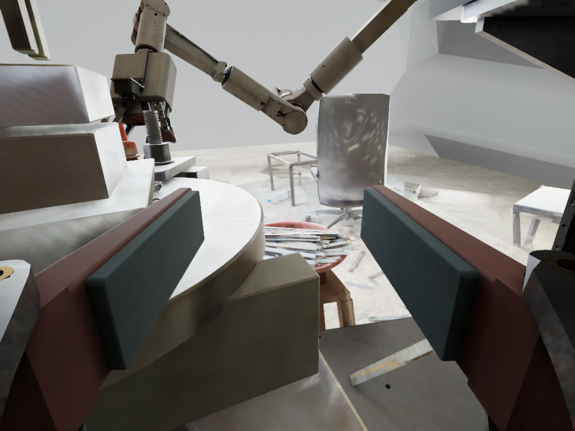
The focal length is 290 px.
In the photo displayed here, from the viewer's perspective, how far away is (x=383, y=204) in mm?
85

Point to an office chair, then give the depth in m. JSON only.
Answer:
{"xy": [356, 156], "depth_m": 1.689}

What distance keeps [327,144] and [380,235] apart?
1.619m

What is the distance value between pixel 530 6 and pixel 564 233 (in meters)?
0.373

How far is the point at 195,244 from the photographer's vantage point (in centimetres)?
9.7

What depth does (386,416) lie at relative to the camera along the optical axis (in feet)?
1.819

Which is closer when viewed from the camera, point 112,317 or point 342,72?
point 112,317

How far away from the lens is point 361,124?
1503 mm

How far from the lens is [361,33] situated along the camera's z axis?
0.631 meters

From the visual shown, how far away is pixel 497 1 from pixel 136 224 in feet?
1.375

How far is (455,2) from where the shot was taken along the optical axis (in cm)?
35.3

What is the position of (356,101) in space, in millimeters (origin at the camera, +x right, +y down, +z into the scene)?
(325, -539, 1358)

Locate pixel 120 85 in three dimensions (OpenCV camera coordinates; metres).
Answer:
(-0.224, -0.175, 0.385)

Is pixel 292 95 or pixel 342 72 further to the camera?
pixel 292 95

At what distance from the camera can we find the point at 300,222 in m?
1.055

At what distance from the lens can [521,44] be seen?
0.358m

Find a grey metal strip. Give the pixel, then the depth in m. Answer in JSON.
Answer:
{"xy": [374, 371], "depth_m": 0.556}

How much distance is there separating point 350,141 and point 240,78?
110.2 centimetres

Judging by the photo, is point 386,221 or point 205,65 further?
point 205,65
